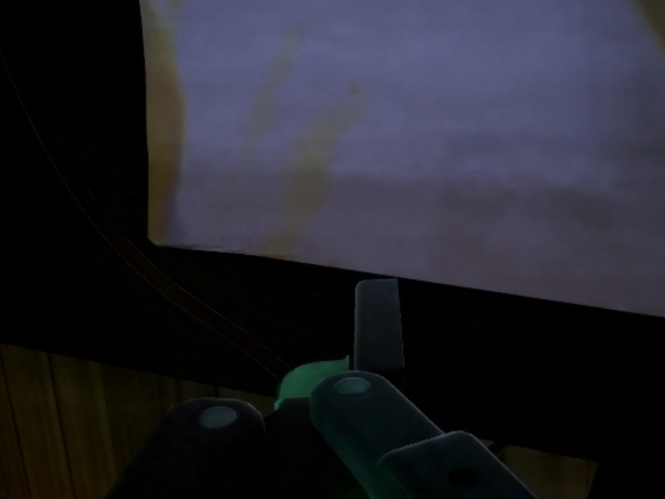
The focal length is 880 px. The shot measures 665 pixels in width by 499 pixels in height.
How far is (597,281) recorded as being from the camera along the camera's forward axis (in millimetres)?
266

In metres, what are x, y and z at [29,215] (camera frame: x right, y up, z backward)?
(-0.127, 0.014, -0.373)

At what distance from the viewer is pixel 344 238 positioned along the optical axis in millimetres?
302

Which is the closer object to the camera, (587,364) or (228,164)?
(587,364)

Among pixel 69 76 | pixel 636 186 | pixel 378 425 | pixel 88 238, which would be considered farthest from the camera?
pixel 88 238

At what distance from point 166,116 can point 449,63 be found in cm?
10.7

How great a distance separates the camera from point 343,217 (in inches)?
11.75

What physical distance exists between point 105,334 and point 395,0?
19.6 cm

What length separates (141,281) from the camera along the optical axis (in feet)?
1.171

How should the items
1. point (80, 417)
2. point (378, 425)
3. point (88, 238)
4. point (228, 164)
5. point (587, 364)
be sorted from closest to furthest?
point (378, 425) < point (587, 364) < point (228, 164) < point (88, 238) < point (80, 417)

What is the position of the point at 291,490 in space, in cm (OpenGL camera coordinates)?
(-0.5, -3.2, -11.6)

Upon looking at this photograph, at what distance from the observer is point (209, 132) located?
0.308 metres

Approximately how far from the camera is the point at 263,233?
0.313 m

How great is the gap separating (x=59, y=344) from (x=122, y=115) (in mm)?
119

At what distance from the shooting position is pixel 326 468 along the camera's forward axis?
0.116 m

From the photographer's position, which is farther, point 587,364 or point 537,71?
point 587,364

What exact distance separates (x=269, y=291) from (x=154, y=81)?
8.6 centimetres

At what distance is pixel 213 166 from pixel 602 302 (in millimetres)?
140

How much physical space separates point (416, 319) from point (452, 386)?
0.089 ft

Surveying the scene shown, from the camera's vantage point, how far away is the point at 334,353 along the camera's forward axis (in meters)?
0.326

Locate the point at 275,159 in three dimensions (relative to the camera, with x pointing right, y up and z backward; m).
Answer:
(-0.020, 0.031, -0.301)

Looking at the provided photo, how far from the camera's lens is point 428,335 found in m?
0.305

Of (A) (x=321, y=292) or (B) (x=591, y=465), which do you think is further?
(B) (x=591, y=465)
